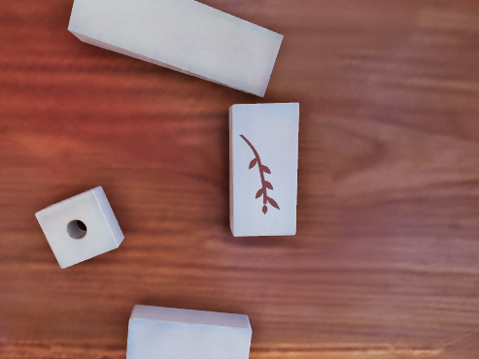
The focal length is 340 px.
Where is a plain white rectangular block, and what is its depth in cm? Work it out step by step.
Location: (174, 328)
Edges: (128, 336), (249, 347)
Span in pixels = sqrt((249 - 128)^2 + (347 - 336)^2) = 121 px
Real span: about 6.1 cm
Depth = focal length * real span / span in pixels = 340 * 6.1 / 121 = 17.1 cm
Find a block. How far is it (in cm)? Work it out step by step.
Location: (272, 139)
Edges: (264, 103), (264, 235)
Span in pixels = 235 - 103 = 132 px
Real span: about 6.0 cm
Depth = focal length * real span / span in pixels = 340 * 6.0 / 132 = 15.5 cm
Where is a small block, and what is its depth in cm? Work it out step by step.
Location: (77, 249)
Edges: (48, 242), (113, 213)
Span in pixels = sqrt((113 - 48)^2 + (242 - 213)^2) = 71 px
Real span: about 3.3 cm
Depth = focal length * real span / span in pixels = 340 * 3.3 / 71 = 15.8 cm
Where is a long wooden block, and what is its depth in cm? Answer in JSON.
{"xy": [208, 38], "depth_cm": 15.2}
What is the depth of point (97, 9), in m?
0.142
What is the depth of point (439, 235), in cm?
17.5
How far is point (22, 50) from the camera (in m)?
0.161
